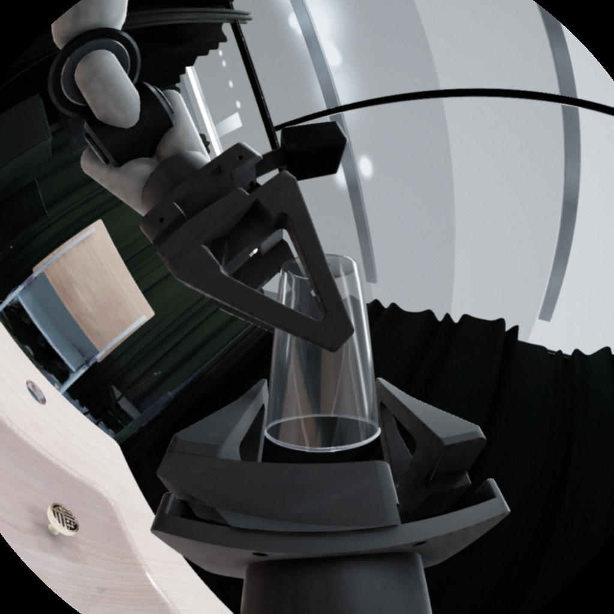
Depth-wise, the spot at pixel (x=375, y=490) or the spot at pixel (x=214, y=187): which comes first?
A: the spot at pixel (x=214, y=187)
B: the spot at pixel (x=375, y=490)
B

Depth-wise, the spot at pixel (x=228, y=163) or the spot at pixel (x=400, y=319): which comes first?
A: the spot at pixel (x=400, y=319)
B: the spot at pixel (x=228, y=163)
B

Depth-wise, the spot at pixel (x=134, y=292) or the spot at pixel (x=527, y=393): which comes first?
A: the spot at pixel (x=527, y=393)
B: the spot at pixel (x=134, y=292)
A

